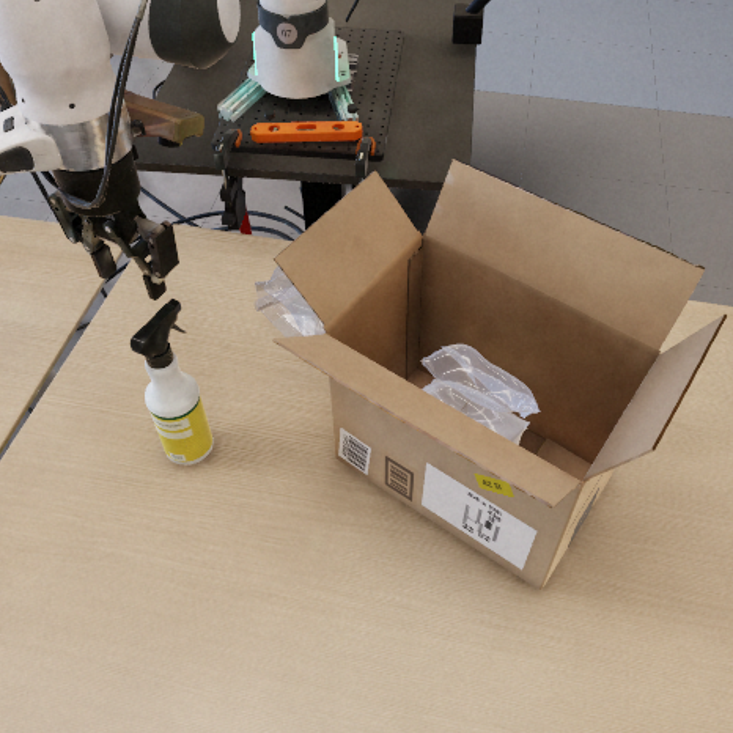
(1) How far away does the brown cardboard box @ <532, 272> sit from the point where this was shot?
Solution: It's 907 millimetres away.
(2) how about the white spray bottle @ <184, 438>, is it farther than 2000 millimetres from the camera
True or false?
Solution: false
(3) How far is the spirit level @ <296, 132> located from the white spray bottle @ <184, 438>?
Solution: 591 millimetres
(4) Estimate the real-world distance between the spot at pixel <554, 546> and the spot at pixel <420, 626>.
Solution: Straight line: 194 millimetres.
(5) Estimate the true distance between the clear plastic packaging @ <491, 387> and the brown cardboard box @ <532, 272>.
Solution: Somewhere around 175 millimetres.
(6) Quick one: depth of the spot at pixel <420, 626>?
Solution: It's roughly 911 millimetres from the lens.
